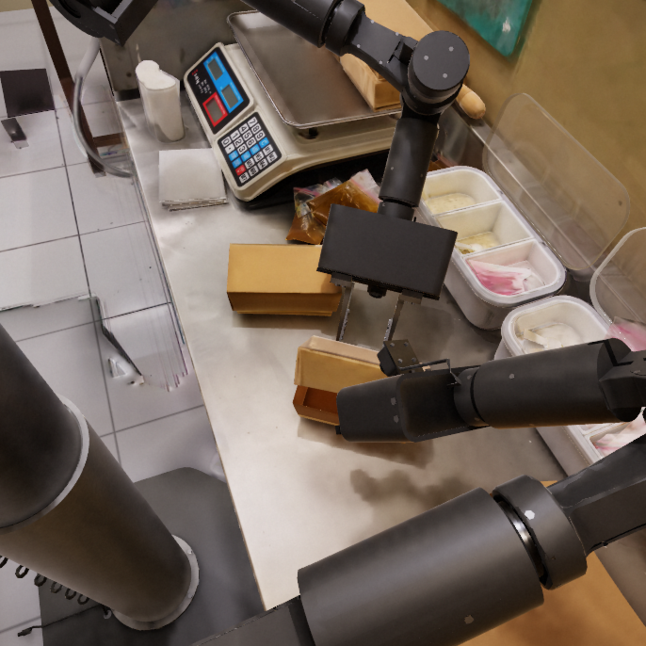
Between the white condiment box at (533, 147) and pixel (203, 533), the greater distance from the camera belongs to pixel (203, 533).
The depth of pixel (401, 333) is 69.5 cm.
Between pixel (509, 318) and pixel (422, 640), the one lying at greater depth is pixel (509, 318).
The estimated distance from the white condiment box at (533, 147) to pixel (422, 640) is 64.1 cm.
Measured from the camera, pixel (363, 150) is 81.3 cm away.
The depth of pixel (308, 276) is 66.3 cm.
In the real scene, pixel (203, 533) and pixel (308, 276) are separated by 92.1 cm, point to point.
